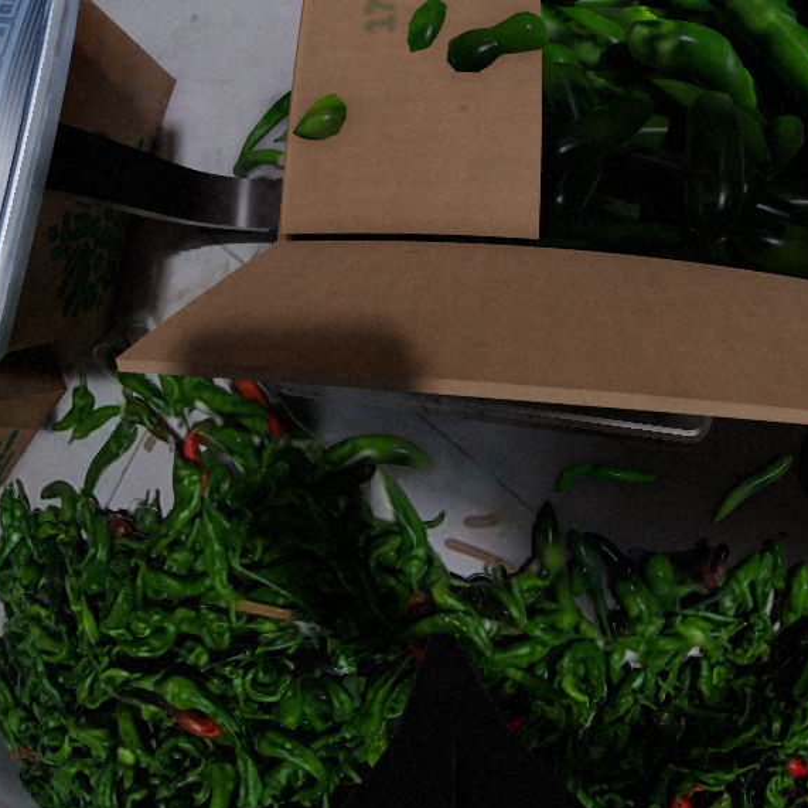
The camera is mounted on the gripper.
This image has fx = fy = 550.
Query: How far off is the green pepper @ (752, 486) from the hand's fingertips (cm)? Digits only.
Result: 44.7
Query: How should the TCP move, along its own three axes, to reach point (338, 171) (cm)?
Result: left 3.1, up 8.8, forward 11.7
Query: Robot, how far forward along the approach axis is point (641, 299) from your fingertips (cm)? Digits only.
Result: 5.2
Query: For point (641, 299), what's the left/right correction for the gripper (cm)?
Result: right 5.0
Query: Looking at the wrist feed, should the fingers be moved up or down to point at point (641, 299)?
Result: up
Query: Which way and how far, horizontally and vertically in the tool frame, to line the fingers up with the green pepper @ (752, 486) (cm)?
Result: right 29.9, down 15.0
